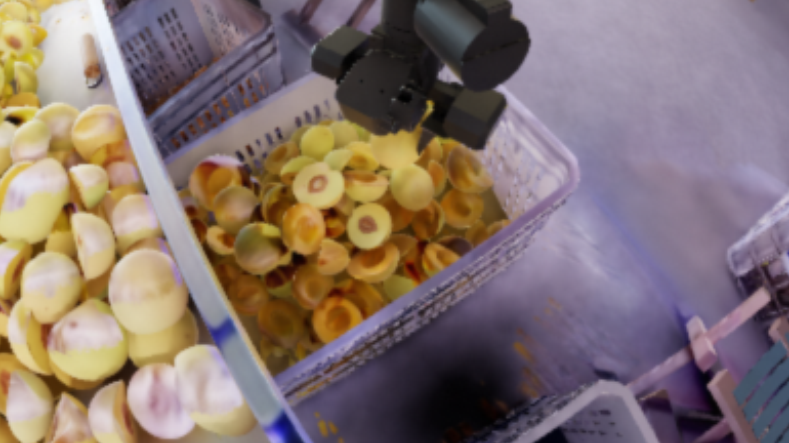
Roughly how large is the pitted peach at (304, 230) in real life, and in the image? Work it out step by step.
Real size ≈ 6.2 cm
Edges: (285, 211), (319, 245)
Size in the image = sqrt((319 - 285)^2 + (245 - 211)^2) = 48 px
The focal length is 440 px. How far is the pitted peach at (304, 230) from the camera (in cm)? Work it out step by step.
Distance from the camera = focal length * real size / size in the image = 440 * 6.2 / 48 = 56.8 cm
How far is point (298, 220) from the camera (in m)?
0.538
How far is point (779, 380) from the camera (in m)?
0.324
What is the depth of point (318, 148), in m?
0.618
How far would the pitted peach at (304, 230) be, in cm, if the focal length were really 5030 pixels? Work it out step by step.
Distance from the camera = focal length * real size / size in the image = 5030 * 6.2 / 48 = 649.7 cm
